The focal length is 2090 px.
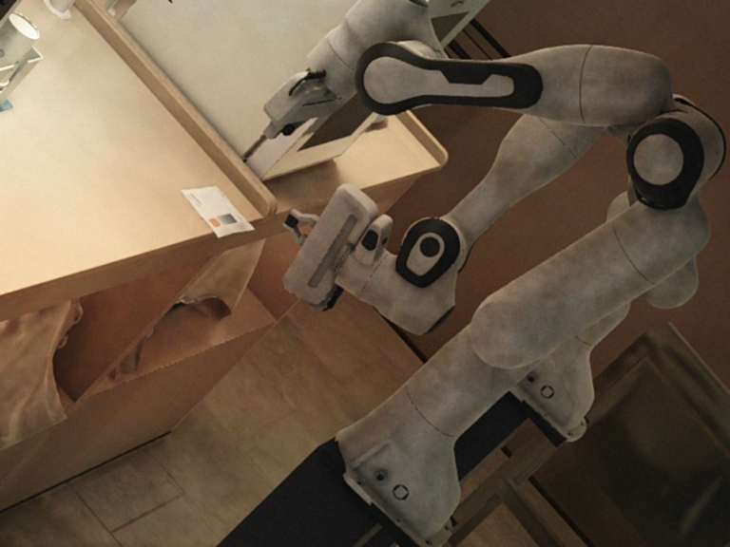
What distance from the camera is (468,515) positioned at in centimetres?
502.0

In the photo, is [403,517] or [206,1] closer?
[403,517]

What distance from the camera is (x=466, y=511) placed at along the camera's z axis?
197.72 inches

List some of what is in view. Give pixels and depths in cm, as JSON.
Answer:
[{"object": "white packet", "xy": [220, 221], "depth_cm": 329.7}]

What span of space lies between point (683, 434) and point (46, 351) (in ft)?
6.01

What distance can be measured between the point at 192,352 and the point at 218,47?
0.79 metres

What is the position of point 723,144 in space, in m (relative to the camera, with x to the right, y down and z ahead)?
(0.493, -0.177, 2.874)

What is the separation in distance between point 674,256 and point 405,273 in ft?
1.82

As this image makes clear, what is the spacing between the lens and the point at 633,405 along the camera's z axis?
4.82 m

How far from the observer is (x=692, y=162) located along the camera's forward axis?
2.73 metres

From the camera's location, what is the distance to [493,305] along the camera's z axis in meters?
2.85

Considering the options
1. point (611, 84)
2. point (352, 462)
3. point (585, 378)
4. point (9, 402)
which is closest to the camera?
point (611, 84)

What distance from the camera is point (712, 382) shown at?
4.71 m

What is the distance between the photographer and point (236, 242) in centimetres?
353.1

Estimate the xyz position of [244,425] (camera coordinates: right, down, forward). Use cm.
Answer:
(-27.7, 35.1, 481.6)

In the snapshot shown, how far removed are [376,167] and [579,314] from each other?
115.3 centimetres

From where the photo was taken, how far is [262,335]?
442.1cm
